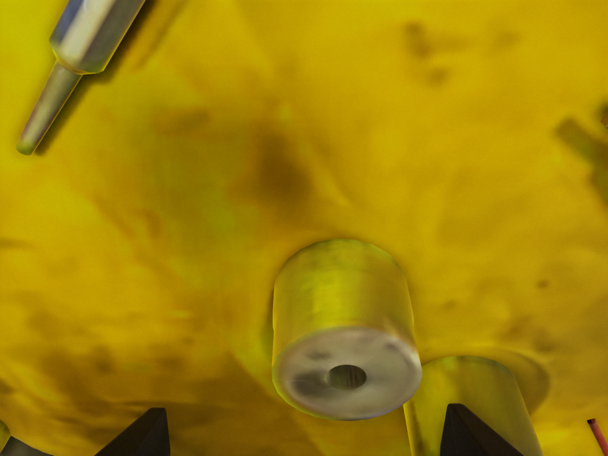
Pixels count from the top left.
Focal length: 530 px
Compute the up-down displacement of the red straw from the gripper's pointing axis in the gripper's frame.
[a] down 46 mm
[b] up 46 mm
[a] down 46 mm
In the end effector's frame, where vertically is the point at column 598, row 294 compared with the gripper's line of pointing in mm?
Up 17 mm.
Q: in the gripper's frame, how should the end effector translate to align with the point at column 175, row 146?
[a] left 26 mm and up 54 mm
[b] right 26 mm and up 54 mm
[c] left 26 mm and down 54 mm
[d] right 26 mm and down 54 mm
[a] left 26 mm and up 54 mm
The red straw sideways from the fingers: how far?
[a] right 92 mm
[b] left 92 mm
[a] right 92 mm
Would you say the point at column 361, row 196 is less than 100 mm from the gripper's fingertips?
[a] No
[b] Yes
[b] Yes
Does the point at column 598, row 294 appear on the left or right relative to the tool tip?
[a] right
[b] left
[a] right
